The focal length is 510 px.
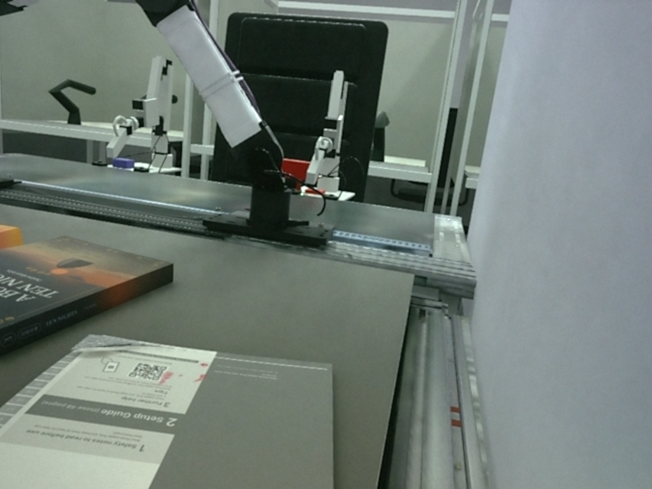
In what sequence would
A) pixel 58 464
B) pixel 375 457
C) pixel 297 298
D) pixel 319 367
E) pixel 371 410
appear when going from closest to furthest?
pixel 58 464 → pixel 375 457 → pixel 371 410 → pixel 319 367 → pixel 297 298

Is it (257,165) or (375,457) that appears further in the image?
(257,165)

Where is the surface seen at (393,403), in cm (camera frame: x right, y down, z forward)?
(6.9, 16.3, 52.8)

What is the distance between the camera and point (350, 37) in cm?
159.9

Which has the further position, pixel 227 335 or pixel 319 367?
pixel 227 335

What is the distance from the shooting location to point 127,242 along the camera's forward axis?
2.197 ft

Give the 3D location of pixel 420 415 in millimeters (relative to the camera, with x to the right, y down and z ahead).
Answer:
(73, 131, 395)

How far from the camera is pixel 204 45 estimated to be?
708mm

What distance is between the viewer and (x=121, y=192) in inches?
39.92

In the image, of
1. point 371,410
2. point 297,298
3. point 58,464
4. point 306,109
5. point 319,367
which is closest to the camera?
point 58,464

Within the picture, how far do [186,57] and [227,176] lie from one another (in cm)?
104.2

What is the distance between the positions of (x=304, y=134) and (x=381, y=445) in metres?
1.460

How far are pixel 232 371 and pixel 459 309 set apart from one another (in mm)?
761

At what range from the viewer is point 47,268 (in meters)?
0.465

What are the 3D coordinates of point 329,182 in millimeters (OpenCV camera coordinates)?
(8, -171, 1399)

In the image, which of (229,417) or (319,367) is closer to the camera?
(229,417)

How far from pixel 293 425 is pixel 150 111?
1.251 metres

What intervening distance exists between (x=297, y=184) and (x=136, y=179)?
392 mm

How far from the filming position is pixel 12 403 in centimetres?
28.4

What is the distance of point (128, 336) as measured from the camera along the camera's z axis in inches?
15.81

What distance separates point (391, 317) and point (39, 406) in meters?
0.326

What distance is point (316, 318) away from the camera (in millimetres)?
488

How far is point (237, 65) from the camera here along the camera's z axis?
1.695m
